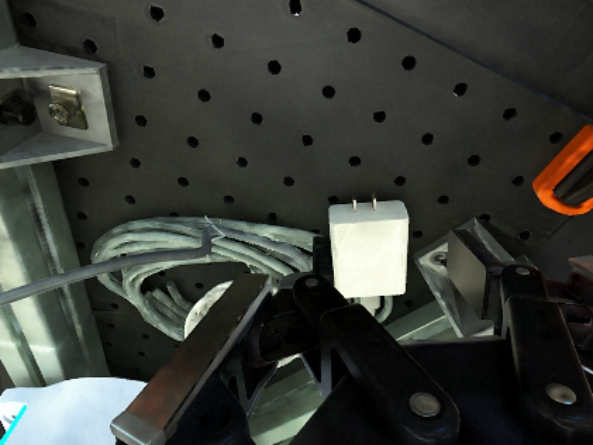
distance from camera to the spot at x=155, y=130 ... 7.5 inches
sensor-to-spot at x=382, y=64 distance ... 6.1 inches
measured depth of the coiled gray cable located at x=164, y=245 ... 8.3 inches
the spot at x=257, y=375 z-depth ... 4.6 inches
